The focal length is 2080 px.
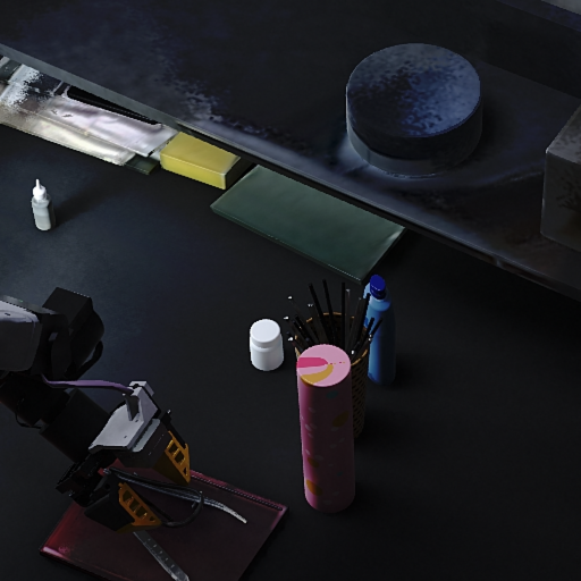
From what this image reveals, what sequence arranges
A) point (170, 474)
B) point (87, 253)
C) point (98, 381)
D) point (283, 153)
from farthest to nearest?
point (87, 253) → point (283, 153) → point (170, 474) → point (98, 381)

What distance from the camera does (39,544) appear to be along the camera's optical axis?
204.0 centimetres

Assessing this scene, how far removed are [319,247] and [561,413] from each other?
33.5 cm

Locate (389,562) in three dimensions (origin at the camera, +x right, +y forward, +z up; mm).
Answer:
(96, 2008, -263)

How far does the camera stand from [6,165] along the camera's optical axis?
2.384 m

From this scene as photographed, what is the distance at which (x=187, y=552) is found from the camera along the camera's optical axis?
6.610 feet

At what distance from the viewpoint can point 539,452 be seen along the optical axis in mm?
2086

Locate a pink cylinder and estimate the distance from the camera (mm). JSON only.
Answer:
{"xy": [329, 423], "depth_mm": 1937}

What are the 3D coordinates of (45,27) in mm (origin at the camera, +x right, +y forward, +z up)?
(-269, 2283, 289)

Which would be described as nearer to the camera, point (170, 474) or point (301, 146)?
point (170, 474)

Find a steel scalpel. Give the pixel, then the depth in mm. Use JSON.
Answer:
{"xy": [149, 545], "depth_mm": 2019}

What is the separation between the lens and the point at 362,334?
203.4cm

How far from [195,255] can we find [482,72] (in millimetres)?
372

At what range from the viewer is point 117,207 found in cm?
233.3

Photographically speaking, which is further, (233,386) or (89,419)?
(233,386)

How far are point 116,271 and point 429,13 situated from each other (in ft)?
1.444

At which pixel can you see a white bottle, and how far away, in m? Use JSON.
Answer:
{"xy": [259, 355], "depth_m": 2.151}

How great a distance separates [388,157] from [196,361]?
0.986 ft

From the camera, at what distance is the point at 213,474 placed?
208.6 centimetres

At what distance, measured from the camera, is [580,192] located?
1969mm
